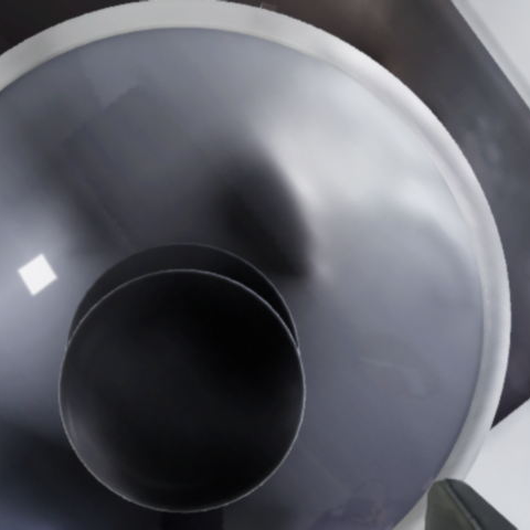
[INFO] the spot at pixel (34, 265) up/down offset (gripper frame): up by 0.9 cm
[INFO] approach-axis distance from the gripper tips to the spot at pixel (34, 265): 6.9 cm
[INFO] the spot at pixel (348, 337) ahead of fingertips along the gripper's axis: 6.2 cm
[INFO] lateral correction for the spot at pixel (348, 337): right
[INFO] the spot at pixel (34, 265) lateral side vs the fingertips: left
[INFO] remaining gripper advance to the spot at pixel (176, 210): 7.5 cm
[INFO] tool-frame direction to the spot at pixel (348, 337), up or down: down
